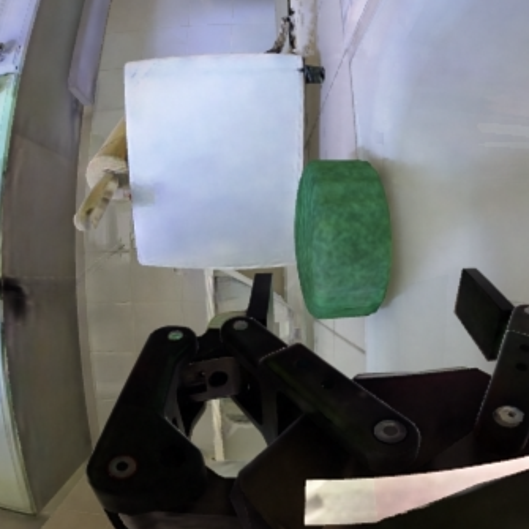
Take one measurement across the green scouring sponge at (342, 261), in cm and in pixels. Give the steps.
Actual size ≈ 8.9 cm
Opposite edges: (342, 159), (342, 317)
Apparent size = 317 - 159 = 158 px
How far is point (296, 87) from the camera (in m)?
0.38
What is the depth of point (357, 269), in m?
0.20
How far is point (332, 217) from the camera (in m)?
0.20
